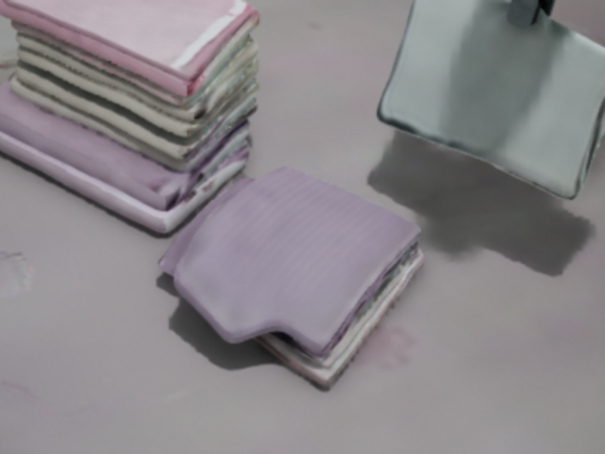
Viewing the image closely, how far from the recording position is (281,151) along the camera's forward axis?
1.193 meters

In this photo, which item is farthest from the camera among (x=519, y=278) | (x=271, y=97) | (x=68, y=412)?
(x=271, y=97)

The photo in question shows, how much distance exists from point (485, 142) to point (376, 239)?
0.111 metres

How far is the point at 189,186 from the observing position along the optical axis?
110.1 centimetres

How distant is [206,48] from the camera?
1072mm

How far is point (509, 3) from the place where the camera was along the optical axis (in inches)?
40.60

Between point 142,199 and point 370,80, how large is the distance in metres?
0.285

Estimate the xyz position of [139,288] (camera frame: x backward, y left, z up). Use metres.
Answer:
(-1.059, 0.124, -0.047)

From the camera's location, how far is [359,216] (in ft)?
3.475

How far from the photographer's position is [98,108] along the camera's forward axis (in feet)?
3.629

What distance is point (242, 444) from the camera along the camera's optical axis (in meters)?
0.958

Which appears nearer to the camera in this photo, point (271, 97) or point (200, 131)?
point (200, 131)

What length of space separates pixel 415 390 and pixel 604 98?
253mm

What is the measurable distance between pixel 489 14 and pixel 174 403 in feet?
1.203

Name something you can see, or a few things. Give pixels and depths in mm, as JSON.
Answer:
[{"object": "folded lilac cloth", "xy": [252, 260], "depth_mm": 1009}]

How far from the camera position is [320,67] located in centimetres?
128.6

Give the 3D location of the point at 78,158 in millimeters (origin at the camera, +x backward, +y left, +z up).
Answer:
(-1112, 179, 55)

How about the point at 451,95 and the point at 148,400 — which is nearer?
the point at 148,400
